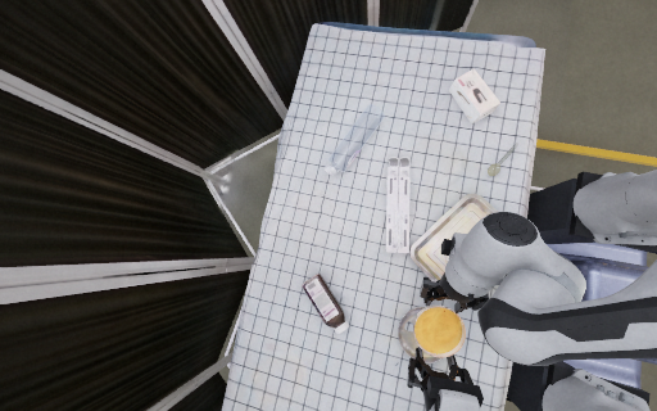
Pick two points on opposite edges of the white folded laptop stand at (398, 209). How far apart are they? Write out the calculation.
True span ~ 27.3 cm
Edge pixels: (398, 158), (398, 253)
Span in pixels = 253 - 158 = 95 px
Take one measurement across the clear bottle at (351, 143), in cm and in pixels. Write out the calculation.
True span ~ 22.1 cm
Edge pixels: (332, 170), (378, 108)
Span in pixels = sqrt((378 - 332)**2 + (170 - 108)**2) = 77 px
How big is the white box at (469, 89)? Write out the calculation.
True span ~ 13.1 cm
Edge pixels: (460, 76), (487, 115)
Span in pixels = sqrt((487 - 460)**2 + (115 - 76)**2) = 47 px
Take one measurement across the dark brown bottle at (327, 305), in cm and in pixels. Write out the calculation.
True span ~ 14.5 cm
Edge pixels: (310, 278), (339, 325)
Span in pixels = sqrt((339 - 310)**2 + (325 - 278)**2) = 55 px
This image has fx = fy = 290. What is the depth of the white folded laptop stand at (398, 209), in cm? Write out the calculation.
Distance from the camera = focal length * true span / span in pixels = 290 * 27.3 / 95 = 83.3 cm
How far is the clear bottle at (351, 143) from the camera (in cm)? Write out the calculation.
Distance from the camera = focal length * true span / span in pixels = 290 * 22.1 / 77 = 83.2 cm
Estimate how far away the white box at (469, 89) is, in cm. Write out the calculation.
Distance from the camera = focal length * true span / span in pixels = 290 * 13.1 / 47 = 80.8 cm
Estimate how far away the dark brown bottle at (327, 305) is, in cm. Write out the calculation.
Distance from the camera = focal length * true span / span in pixels = 290 * 14.5 / 55 = 76.5 cm
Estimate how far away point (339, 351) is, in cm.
80.7
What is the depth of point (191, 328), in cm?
107.0
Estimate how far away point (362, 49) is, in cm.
94.1
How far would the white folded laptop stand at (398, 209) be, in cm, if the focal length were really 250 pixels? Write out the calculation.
Distance from the camera = focal length * true span / span in pixels = 250 * 27.3 / 95 = 71.8 cm
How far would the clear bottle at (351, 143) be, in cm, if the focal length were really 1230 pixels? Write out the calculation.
Distance from the camera = focal length * true span / span in pixels = 1230 * 22.1 / 77 = 353.0 cm
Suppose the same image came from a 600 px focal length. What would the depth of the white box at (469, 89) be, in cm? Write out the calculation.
Distance from the camera = focal length * true span / span in pixels = 600 * 13.1 / 47 = 167.2 cm
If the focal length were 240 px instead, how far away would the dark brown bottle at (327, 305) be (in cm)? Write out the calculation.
Distance from the camera = focal length * true span / span in pixels = 240 * 14.5 / 55 = 63.3 cm
